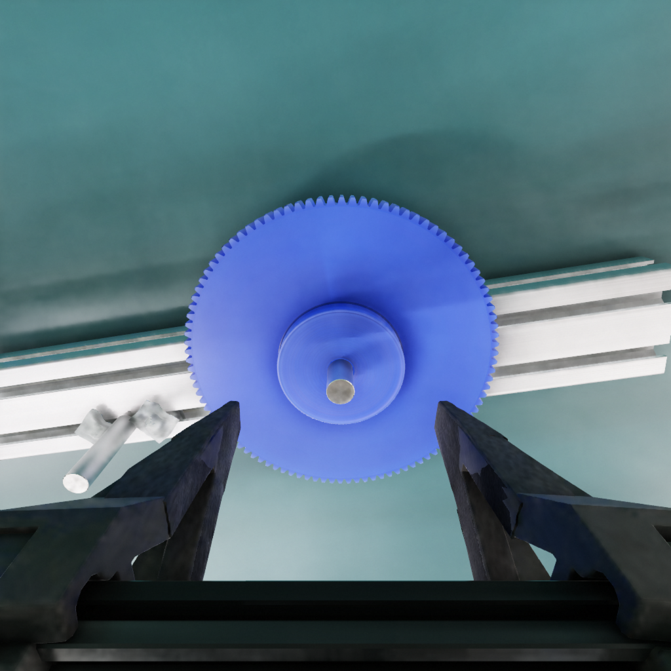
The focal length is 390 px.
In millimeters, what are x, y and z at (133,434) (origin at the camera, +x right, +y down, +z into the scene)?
(-121, 59, 235)

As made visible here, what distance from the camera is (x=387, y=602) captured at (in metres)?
0.065

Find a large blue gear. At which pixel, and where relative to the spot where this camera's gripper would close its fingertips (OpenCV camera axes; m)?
[431,341], offset (0.045, -0.029, 0.037)

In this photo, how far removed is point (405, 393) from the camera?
7.78 inches

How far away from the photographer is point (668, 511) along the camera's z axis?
72 millimetres

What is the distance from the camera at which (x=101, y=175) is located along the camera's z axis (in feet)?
0.685

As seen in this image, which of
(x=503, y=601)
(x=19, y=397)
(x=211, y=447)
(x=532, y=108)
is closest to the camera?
(x=503, y=601)

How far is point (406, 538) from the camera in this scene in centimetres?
30.5

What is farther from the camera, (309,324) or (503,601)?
(309,324)

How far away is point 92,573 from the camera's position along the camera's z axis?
6.4 centimetres

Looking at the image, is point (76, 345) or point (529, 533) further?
point (76, 345)

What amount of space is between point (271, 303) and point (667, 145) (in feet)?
0.712

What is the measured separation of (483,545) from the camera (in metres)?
0.109

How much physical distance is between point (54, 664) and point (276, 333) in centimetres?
13.6

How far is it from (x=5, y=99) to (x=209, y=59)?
0.106 meters

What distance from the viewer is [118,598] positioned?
0.065 metres

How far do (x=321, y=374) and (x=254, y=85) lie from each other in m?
0.146

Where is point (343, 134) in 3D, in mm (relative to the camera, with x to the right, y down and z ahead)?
(4, -103, 200)
